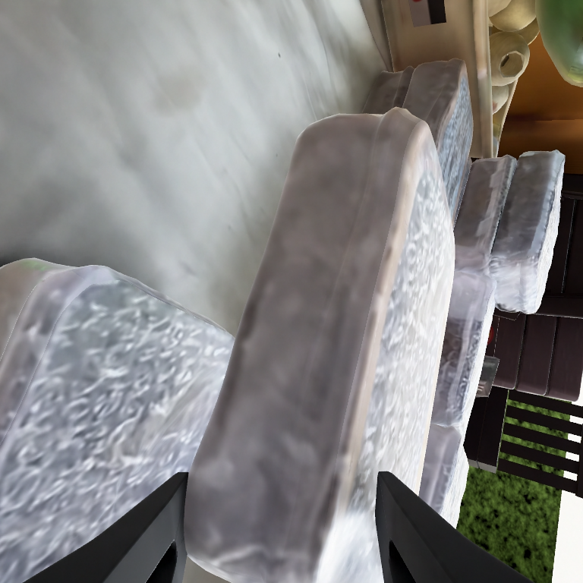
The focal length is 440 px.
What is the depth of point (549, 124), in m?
1.16
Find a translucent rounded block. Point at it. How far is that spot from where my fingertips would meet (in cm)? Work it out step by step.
Where the fingertips would meet: at (284, 492), depth ≈ 10.7 cm
Translucent rounded block: at (524, 256), depth ≈ 38.4 cm
Forward = object depth - fingertip depth = 38.4 - 10.7 = 27.7 cm
Right of the fingertips ≈ 20.4 cm
Down from the fingertips ≈ -7.9 cm
Total distance = sqrt(forward^2 + right^2 + down^2) = sqrt(27.7^2 + 20.4^2 + (-7.9)^2) = 35.3 cm
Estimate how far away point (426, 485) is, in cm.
29.8
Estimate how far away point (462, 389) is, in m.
0.34
